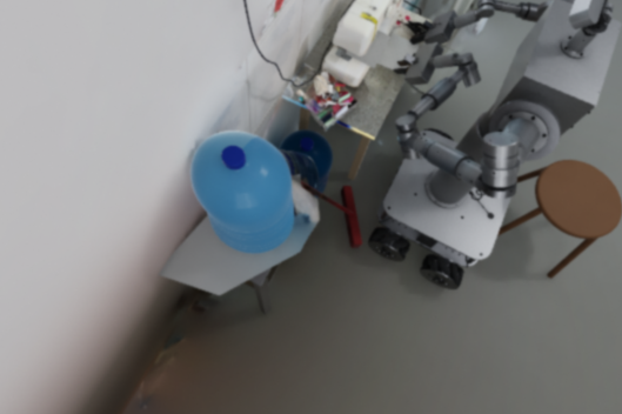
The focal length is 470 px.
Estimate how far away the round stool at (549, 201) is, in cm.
198.2
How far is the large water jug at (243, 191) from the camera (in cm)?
117.2
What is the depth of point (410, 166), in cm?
215.3
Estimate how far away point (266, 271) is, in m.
1.49
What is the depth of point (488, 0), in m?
1.63
